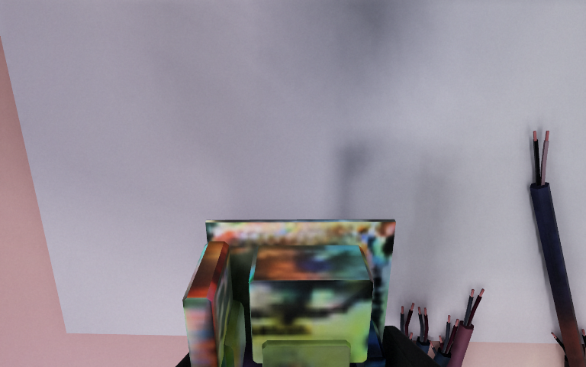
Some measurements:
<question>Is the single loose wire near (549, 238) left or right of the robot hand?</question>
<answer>right</answer>
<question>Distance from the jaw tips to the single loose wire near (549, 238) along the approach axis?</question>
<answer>5.2 cm</answer>
